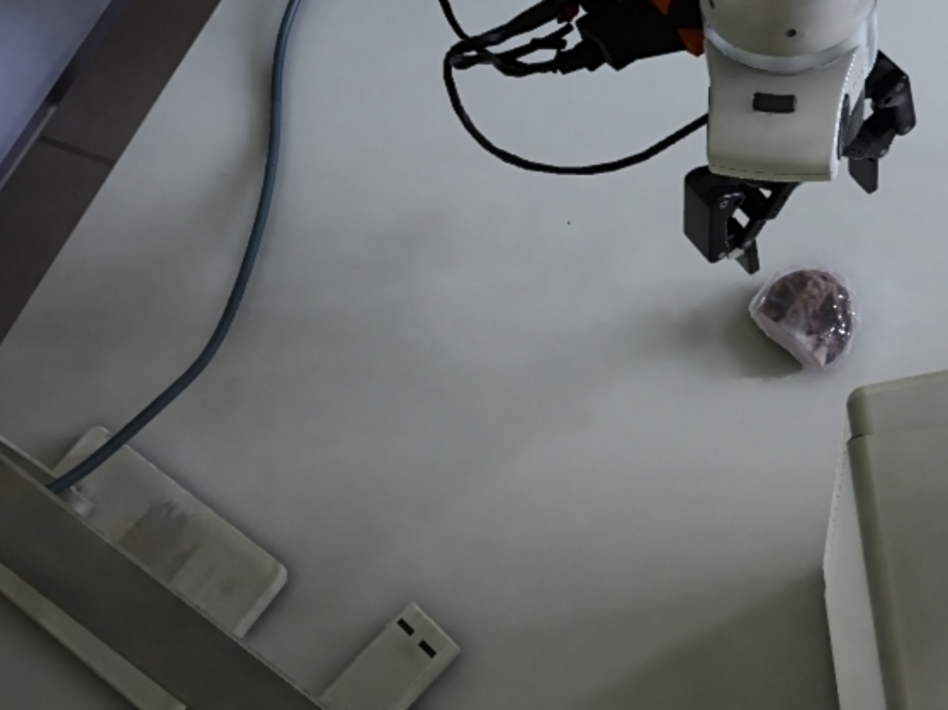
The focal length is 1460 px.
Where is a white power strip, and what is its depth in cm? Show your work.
Position in the image: (415, 656)
Edge pixels: (364, 648), (415, 698)
Apparent span = sqrt((415 - 364)^2 + (698 - 648)^2) = 71 px
True span ≈ 4.4 cm
Depth = focal length * true span / apparent span = 1460 * 4.4 / 71 = 90.5 cm
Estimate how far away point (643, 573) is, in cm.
93.4
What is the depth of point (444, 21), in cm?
114.8
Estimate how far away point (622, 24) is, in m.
0.78
